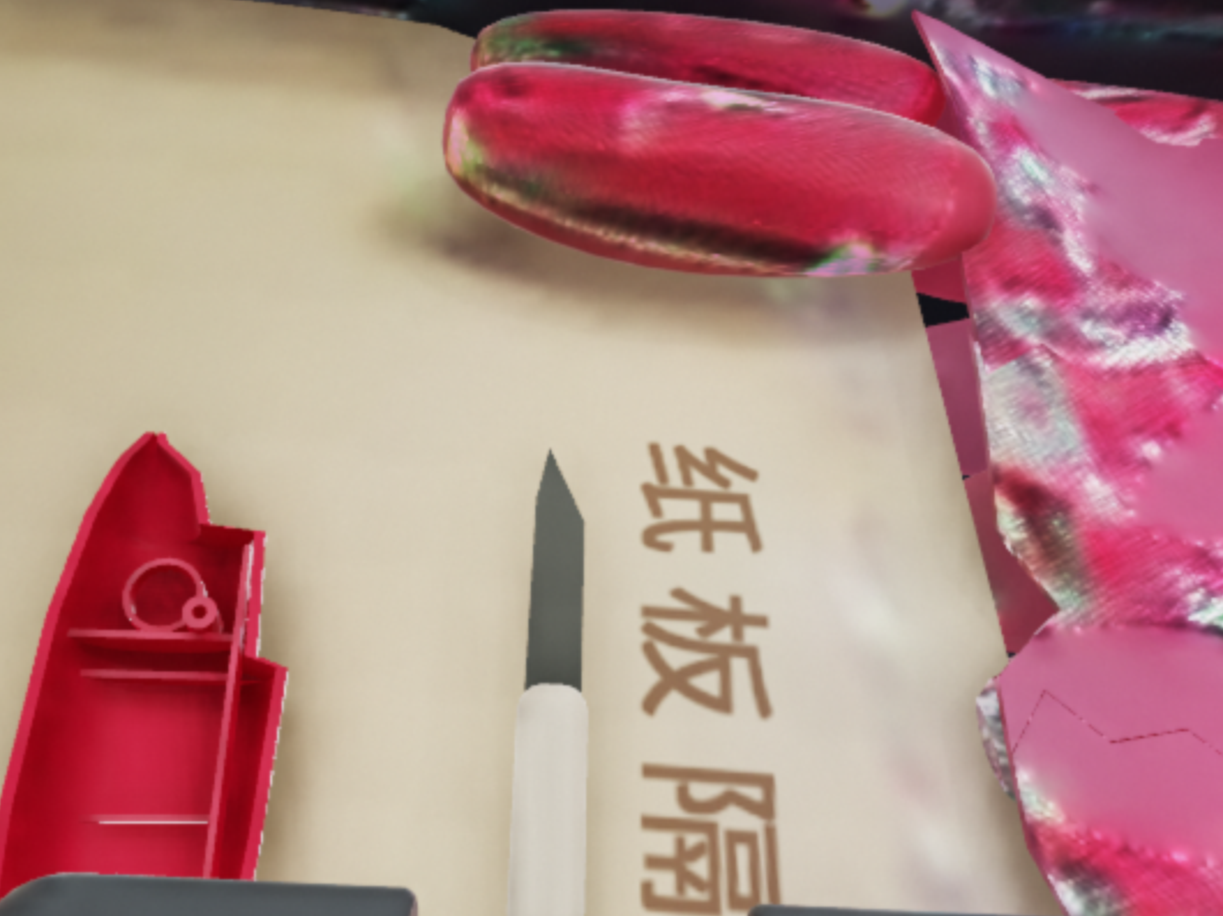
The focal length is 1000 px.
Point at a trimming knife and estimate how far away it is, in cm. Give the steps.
Position in the image: (554, 804)
Edges: (517, 712), (588, 714)
Apparent span = √((588 − 517)² + (714 − 712)²) = 71 px
Physical span ≈ 1.1 cm
Distance from the camera = focal length × physical span ÷ apparent span = 1000 × 1.1 ÷ 71 = 15.5 cm
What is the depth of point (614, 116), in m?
0.217
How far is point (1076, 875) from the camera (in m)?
0.169
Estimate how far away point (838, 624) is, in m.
0.204
